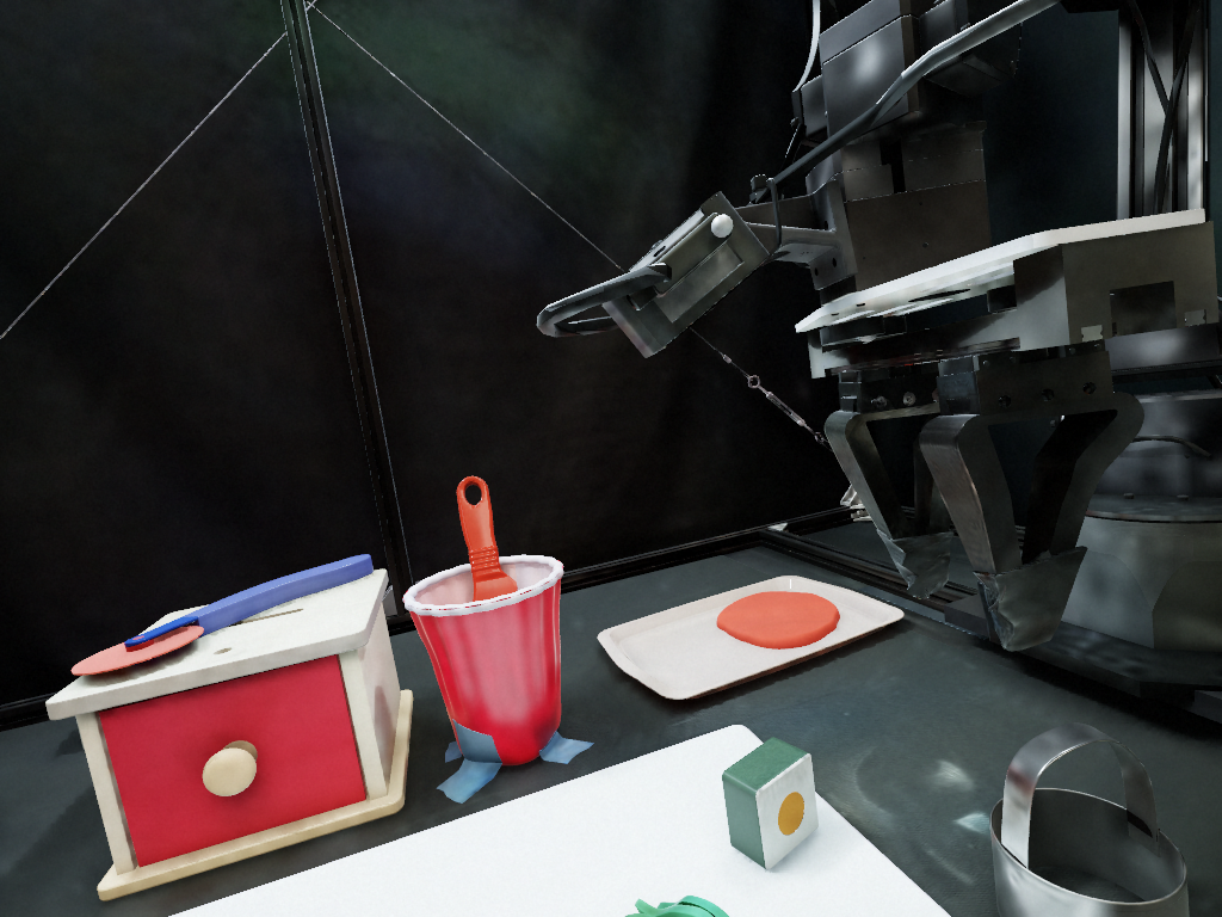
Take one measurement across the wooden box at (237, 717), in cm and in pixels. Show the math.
Physical size: about 12.5 cm
Opposite edges: (212, 633), (277, 849)
Apparent size = sqrt((277 - 212)^2 + (849 - 633)^2) = 226 px
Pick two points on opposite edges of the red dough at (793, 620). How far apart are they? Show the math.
Physical size: about 9.8 cm
Opposite edges: (717, 620), (838, 620)
Apparent size = 838 - 717 = 121 px
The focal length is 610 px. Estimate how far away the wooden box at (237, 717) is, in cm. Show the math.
Depth = focal length * physical size / apparent size = 610 * 12.5 / 226 = 33.7 cm
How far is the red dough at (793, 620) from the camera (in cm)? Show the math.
Depth = focal length * physical size / apparent size = 610 * 9.8 / 121 = 49.4 cm
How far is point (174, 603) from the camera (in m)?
0.599
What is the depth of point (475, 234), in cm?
66.6
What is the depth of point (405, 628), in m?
0.640
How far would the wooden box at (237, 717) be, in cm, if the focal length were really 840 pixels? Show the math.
Depth = focal length * physical size / apparent size = 840 * 12.5 / 226 = 46.5 cm
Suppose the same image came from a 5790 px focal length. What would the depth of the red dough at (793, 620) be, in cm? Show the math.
Depth = focal length * physical size / apparent size = 5790 * 9.8 / 121 = 468.9 cm
